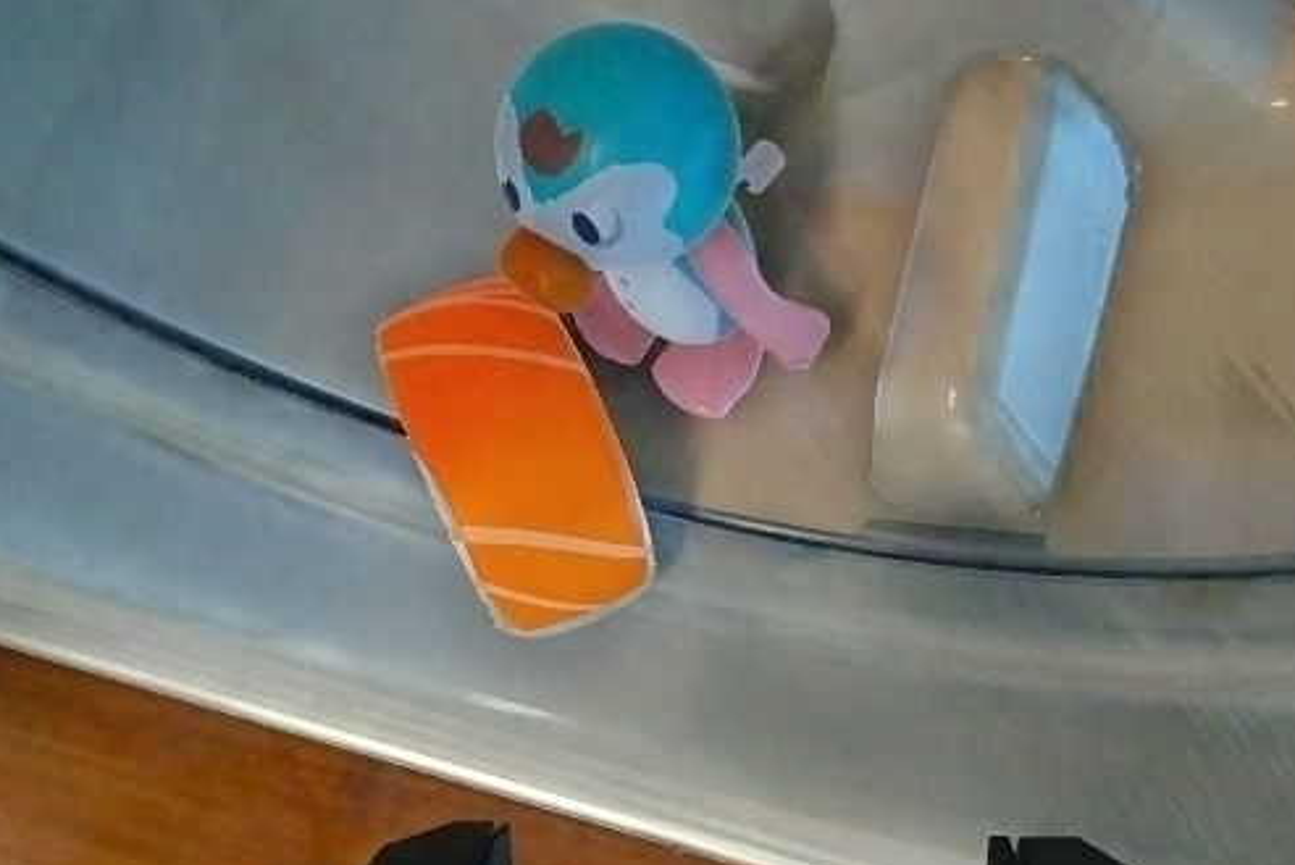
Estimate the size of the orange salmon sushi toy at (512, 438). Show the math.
True size ≈ 5.8 cm
Opposite edges: (448, 289), (590, 620)
Apparent size = √((590 - 448)² + (620 - 289)²) = 360 px
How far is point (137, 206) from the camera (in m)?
0.201
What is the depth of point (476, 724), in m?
0.226
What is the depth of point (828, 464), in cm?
21.4
